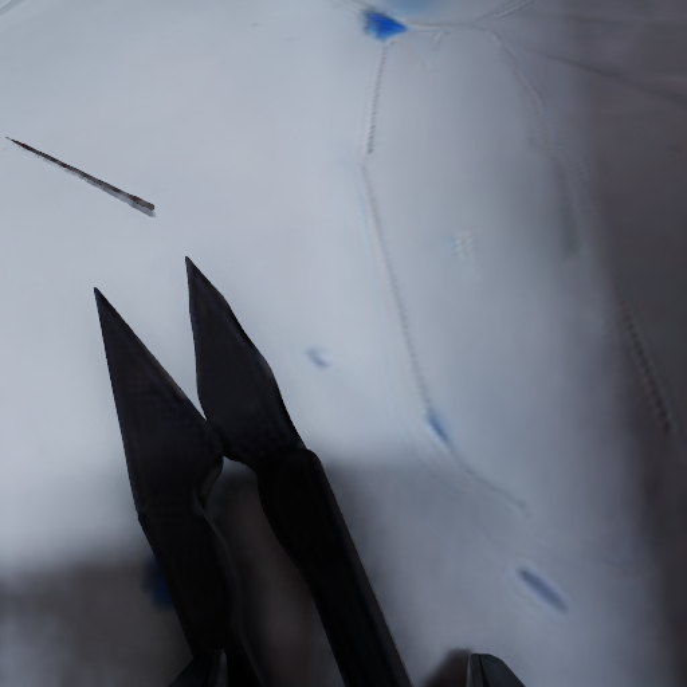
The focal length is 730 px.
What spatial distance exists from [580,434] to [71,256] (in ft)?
0.320

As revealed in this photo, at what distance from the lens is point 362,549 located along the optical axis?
0.359 feet

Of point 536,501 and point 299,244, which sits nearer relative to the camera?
point 536,501

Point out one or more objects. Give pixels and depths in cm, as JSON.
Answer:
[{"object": "dark thread snips", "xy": [242, 417], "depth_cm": 11.6}]

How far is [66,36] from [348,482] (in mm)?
145

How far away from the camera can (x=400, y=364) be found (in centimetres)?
12.5

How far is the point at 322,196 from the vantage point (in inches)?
5.81

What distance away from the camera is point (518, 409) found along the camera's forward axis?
4.73 inches

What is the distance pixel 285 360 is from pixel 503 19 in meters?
0.107

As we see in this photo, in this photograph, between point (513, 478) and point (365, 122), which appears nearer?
point (513, 478)

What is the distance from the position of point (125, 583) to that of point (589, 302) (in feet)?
0.294

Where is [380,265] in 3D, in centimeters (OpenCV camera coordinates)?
(0.7, -1.5, 13.7)

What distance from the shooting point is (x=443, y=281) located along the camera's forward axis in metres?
0.135

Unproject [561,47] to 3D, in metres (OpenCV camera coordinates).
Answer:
(0.050, -0.068, 0.168)

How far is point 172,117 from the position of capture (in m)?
0.163

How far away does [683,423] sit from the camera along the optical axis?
0.117 m

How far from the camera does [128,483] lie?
11.7 centimetres

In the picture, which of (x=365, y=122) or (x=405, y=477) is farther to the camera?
(x=365, y=122)
